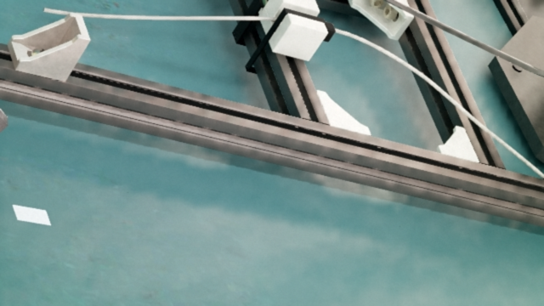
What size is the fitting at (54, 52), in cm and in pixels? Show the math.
Actual span ≈ 3.9 cm
Endpoints: (14, 68), (90, 38)
Apparent span = √((90 − 14)² + (68 − 38)²) = 82 px
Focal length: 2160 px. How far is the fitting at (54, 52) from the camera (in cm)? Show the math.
Depth = focal length × actual span / apparent span = 2160 × 3.9 / 82 = 102.7 cm
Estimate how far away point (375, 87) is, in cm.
129.9
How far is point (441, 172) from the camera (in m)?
1.192
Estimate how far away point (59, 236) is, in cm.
103.1
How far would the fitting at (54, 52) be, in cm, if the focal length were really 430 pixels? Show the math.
Depth = focal length × actual span / apparent span = 430 × 3.9 / 82 = 20.5 cm
